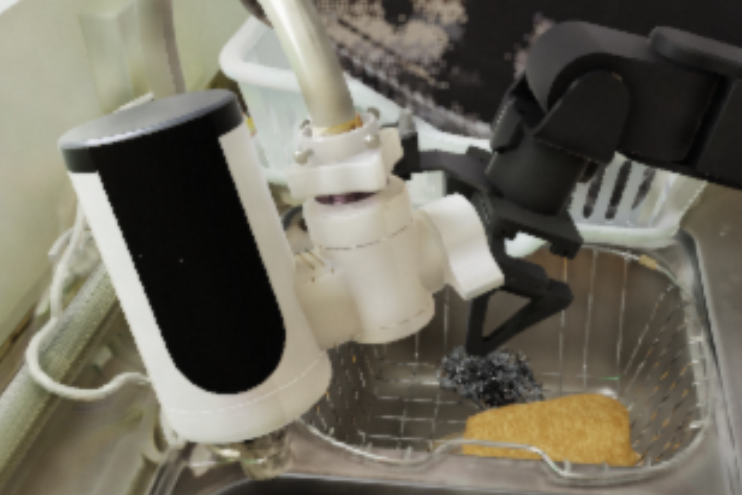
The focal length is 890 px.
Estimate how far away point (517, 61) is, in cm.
69.2
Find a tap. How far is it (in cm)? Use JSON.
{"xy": [166, 260], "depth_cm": 29.8}
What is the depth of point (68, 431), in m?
0.590
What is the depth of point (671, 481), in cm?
57.7
